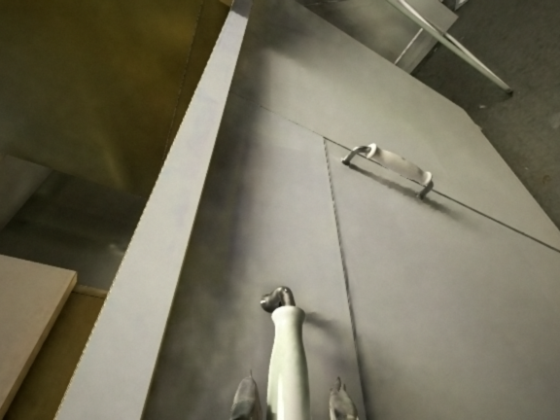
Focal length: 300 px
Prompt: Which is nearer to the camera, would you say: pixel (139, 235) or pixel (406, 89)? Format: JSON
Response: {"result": "pixel (139, 235)"}

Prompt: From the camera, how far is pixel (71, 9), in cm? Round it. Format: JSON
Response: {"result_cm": 47}

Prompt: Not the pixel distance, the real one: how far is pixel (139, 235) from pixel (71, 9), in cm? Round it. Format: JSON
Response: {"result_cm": 51}

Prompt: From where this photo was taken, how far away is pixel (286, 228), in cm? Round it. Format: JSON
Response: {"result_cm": 25}

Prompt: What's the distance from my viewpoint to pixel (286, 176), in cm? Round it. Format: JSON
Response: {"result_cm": 29}

